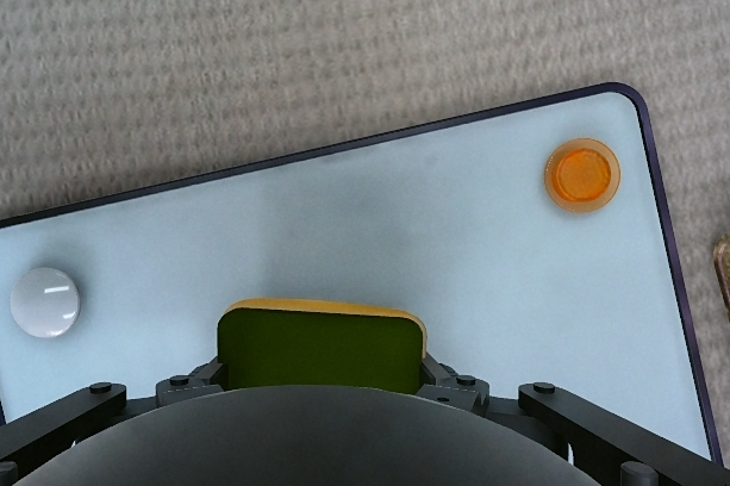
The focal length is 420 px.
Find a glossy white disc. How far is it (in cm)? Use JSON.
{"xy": [50, 290], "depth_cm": 17.2}
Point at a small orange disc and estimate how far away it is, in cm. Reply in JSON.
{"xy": [578, 169], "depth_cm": 16.8}
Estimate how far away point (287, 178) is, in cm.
17.9
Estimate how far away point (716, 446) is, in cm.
17.6
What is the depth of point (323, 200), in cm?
17.9
